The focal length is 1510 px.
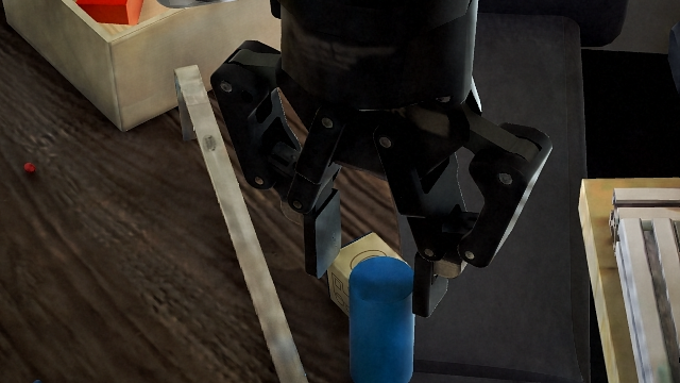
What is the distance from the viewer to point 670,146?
2.363 m

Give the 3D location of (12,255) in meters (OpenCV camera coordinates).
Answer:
(-0.164, 0.032, 0.756)

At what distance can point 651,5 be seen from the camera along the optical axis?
2301 millimetres

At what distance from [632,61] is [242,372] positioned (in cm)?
177.9

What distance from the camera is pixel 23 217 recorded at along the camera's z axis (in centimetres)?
77.7

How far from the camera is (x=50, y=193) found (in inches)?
31.13

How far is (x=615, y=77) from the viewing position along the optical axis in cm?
240.2

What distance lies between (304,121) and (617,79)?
6.124 ft

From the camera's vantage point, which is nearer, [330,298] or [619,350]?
[330,298]

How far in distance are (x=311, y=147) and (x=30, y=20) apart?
32.6 cm

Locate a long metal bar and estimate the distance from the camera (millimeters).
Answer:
[219, 170], 751 millimeters

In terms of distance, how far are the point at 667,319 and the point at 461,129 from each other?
19.76 inches

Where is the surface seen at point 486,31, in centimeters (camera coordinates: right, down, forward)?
(19.3, -21.2, 199.6)

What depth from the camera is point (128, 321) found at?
0.722 meters

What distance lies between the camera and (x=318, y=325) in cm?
71.9

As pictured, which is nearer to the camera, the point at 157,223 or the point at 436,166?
the point at 436,166

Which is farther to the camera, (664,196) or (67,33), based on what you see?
(664,196)

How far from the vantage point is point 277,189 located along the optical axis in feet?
2.095
